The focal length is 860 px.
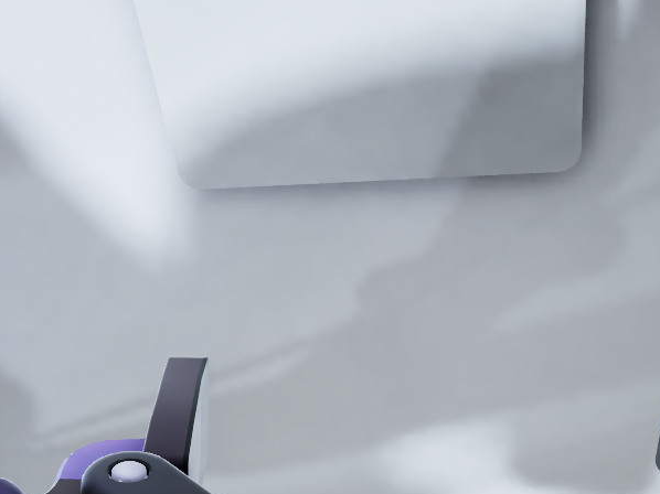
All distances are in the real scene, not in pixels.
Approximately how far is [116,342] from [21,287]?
1.46 inches

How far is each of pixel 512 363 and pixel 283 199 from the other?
0.096m

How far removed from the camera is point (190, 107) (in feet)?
0.805

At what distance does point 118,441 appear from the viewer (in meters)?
0.128

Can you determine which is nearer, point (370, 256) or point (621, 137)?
point (621, 137)

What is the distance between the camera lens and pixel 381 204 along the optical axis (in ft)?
0.861

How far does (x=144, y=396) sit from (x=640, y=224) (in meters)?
0.183

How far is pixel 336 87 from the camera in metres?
0.235

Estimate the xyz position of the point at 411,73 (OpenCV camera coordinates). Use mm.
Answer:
(21, -46, 230)

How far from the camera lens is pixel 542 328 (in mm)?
279

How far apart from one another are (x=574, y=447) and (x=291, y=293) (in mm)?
117

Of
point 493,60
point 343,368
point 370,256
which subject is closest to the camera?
point 493,60

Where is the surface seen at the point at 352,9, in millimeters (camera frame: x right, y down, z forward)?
(6, -61, 224)

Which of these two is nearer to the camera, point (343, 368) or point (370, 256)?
point (370, 256)

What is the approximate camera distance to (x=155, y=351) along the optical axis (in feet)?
0.993

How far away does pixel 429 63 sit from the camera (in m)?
0.228

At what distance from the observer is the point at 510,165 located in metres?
0.239

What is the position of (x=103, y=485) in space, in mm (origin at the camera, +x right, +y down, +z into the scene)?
(-29, 30, 107)

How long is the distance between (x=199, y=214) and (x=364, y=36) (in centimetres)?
8.1

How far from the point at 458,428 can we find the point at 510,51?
14.2 cm

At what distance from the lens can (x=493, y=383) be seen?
293mm

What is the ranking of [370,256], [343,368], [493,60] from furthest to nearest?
[343,368] → [370,256] → [493,60]
